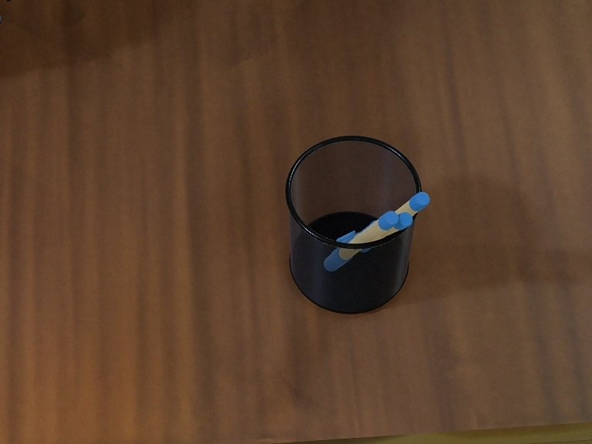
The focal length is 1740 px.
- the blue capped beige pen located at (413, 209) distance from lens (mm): 1094
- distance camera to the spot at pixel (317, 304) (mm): 1191
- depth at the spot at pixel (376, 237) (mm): 1110
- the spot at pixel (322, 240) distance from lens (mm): 1116
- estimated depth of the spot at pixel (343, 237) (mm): 1195
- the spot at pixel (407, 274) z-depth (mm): 1205
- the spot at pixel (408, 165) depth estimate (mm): 1148
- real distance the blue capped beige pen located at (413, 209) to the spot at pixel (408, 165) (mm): 62
